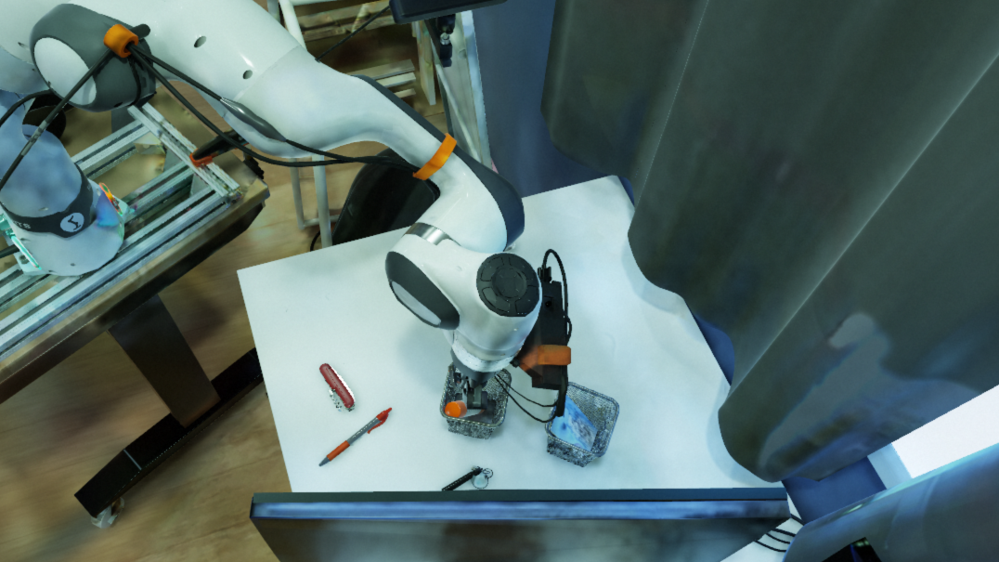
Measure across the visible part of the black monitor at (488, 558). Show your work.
Physical span: about 56.2 cm
Edges: (279, 560), (728, 557)
Span in pixels = sqrt((728 - 279)^2 + (560 - 557)^2) = 449 px
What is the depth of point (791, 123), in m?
0.91
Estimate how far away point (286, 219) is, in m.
2.29
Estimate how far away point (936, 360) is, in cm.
78.6
